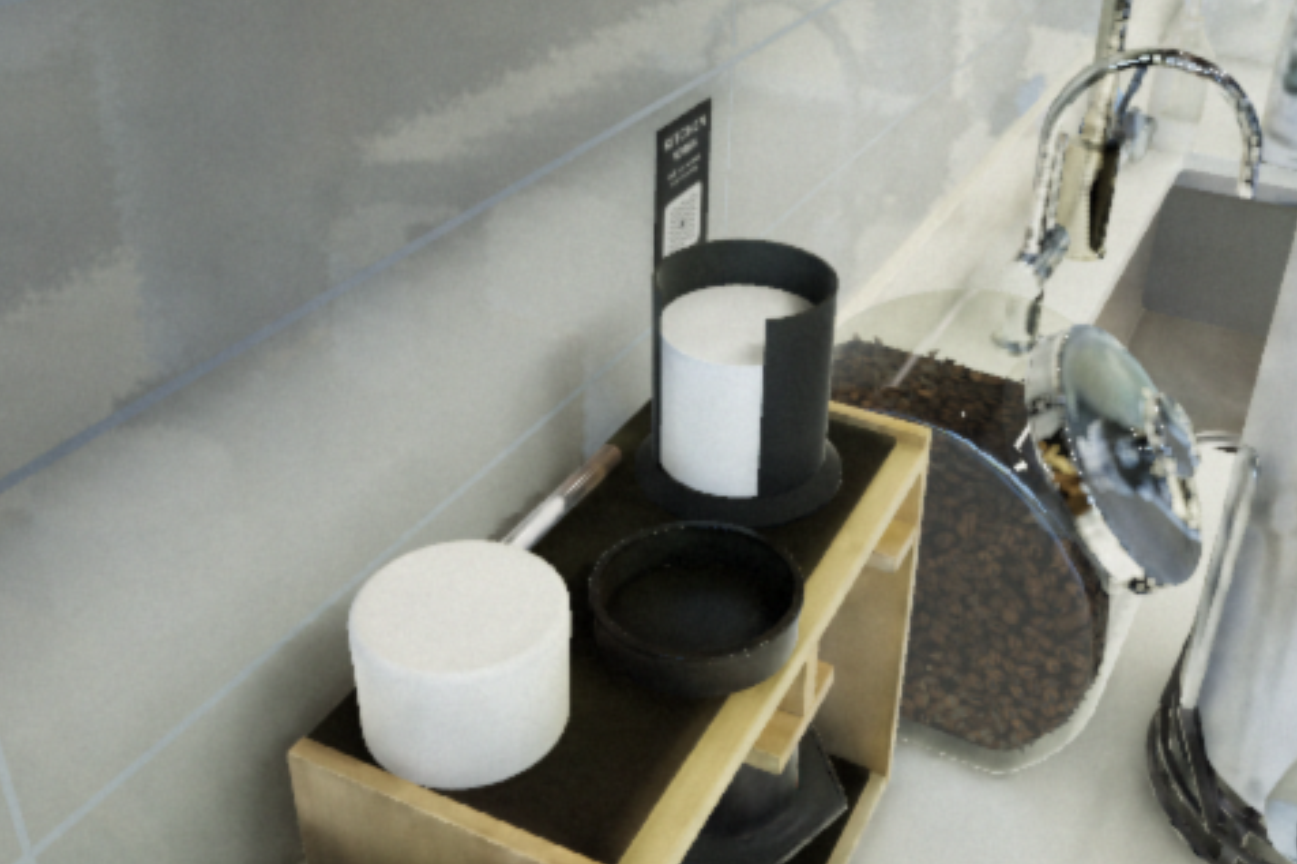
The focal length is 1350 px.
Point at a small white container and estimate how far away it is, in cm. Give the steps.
Position in the image: (464, 677)
Opposite edges: (459, 539), (459, 787)
Size in pixels = 787 − 539 = 248 px
Real size ≈ 7.2 cm
Depth = focal length × real size ÷ size in pixels = 1350 × 7.2 ÷ 248 = 39.2 cm
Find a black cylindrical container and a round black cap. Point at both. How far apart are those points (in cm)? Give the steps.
Black cylindrical container: at (737, 369), depth ≈ 46.7 cm
Round black cap: at (720, 606), depth ≈ 44.9 cm
Gap in the image plane ≈ 7.9 cm
Depth gap = 46.7 − 44.9 = 1.8 cm
Total distance = √(gap in the image plane² + depth gap²) = √(7.9² + 1.8²) = 8.1 cm
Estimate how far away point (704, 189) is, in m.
0.617
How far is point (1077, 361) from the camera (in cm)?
60.5
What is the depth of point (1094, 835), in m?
0.619
